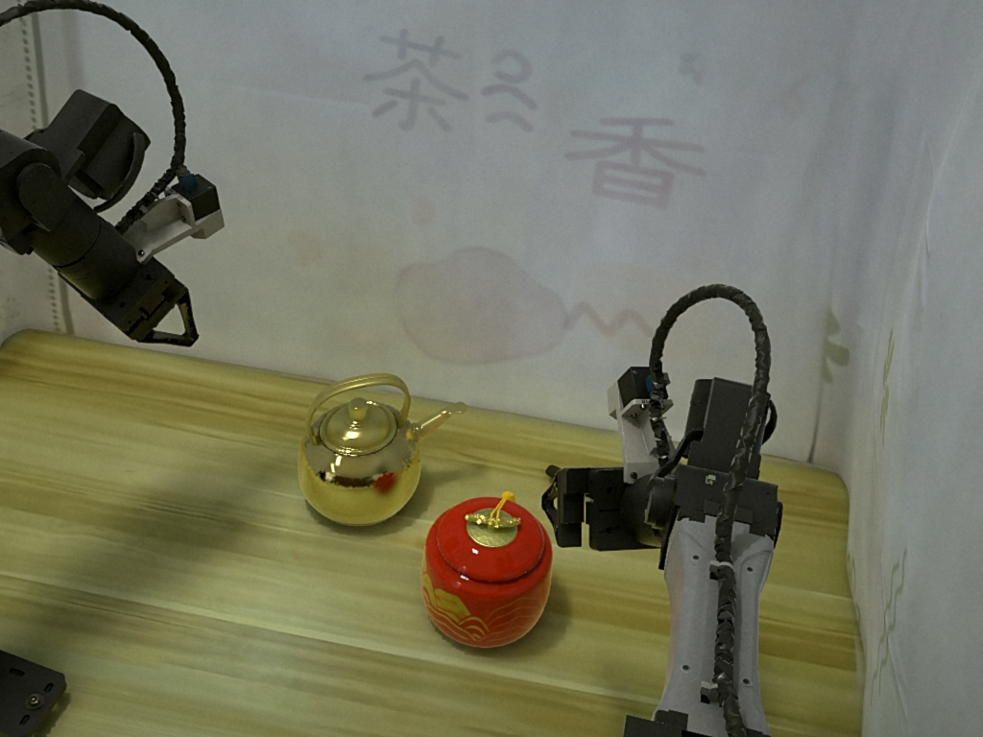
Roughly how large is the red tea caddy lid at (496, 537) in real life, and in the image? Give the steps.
Real size ≈ 10.0 cm
Endpoints: (439, 548), (541, 529)
Apparent size = √((541 - 439)² + (548 - 529)²) = 104 px
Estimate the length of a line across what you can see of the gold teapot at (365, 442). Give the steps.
Real size ≈ 16.7 cm
Endpoints: (320, 513), (404, 382)
Apparent size = √((404 - 320)² + (513 - 382)²) = 156 px
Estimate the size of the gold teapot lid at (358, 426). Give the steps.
Real size ≈ 8.0 cm
Endpoints: (325, 444), (390, 411)
Apparent size = √((390 - 325)² + (444 - 411)²) = 73 px
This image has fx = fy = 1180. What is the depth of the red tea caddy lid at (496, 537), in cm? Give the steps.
Distance = focal length × real size / apparent size = 1180 × 10.0 / 104 = 113.5 cm
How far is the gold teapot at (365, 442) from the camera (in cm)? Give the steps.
Distance = focal length × real size / apparent size = 1180 × 16.7 / 156 = 126.3 cm
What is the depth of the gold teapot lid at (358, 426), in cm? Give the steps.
Distance = focal length × real size / apparent size = 1180 × 8.0 / 73 = 129.3 cm
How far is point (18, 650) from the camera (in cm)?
110.8
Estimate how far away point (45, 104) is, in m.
1.223
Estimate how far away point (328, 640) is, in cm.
114.4
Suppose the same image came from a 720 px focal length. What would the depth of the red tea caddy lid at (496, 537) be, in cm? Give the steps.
Distance = focal length × real size / apparent size = 720 × 10.0 / 104 = 69.2 cm
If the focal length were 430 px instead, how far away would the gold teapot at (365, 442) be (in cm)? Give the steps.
Distance = focal length × real size / apparent size = 430 × 16.7 / 156 = 46.0 cm
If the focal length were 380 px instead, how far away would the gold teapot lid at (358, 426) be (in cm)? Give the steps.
Distance = focal length × real size / apparent size = 380 × 8.0 / 73 = 41.6 cm
